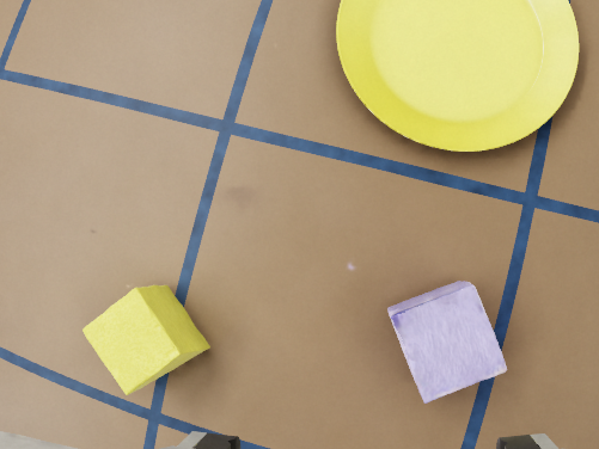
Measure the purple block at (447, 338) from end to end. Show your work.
Physical span ≈ 5.6 cm
Endpoints: (405, 355), (490, 322)
Apparent span = √((490 − 405)² + (355 − 322)²) = 91 px
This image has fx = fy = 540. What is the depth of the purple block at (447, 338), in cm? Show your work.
Depth = focal length × physical span / apparent span = 540 × 5.6 / 91 = 33.2 cm
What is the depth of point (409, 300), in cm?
37.3
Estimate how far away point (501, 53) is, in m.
0.41
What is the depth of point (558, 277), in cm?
38.4
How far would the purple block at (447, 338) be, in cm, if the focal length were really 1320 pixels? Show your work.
Depth = focal length × physical span / apparent span = 1320 × 5.6 / 91 = 81.2 cm
